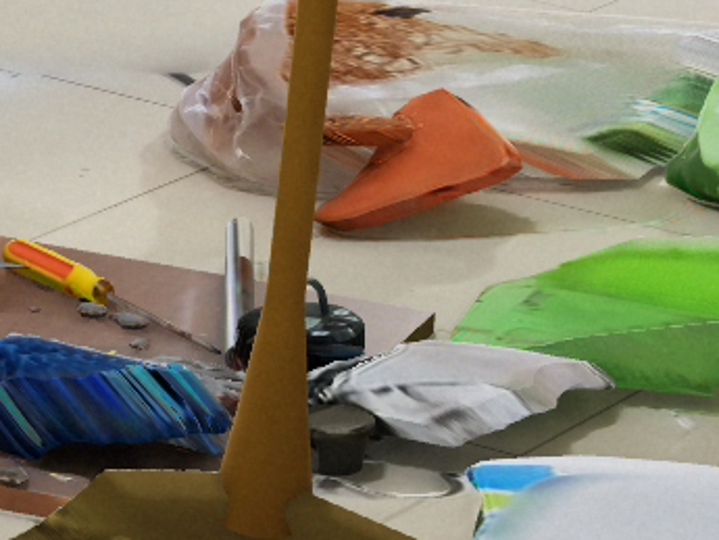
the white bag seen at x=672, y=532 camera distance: 386 cm
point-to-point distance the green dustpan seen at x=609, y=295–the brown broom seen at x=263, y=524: 101 cm
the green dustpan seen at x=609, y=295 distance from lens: 458 cm
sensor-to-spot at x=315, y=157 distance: 351 cm
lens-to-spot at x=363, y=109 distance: 482 cm
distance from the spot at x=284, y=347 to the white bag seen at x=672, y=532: 43 cm
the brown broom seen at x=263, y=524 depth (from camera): 363 cm
